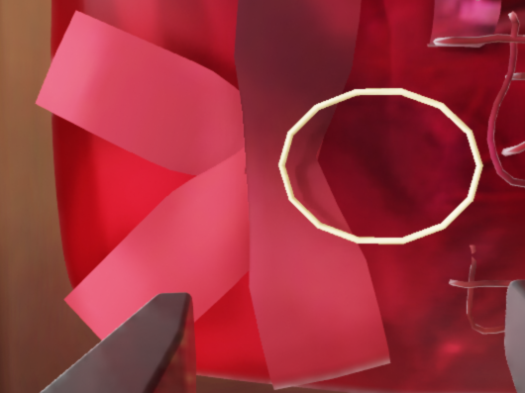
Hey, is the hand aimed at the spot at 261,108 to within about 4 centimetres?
yes

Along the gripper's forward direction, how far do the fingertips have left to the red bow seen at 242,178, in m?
around 0.034 metres

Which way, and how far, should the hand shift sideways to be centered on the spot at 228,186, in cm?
1.5 centimetres left

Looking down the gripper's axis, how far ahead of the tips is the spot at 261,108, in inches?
around 1.2 inches

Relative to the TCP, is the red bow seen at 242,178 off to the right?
no

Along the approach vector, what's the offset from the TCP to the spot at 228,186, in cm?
around 3.4 centimetres

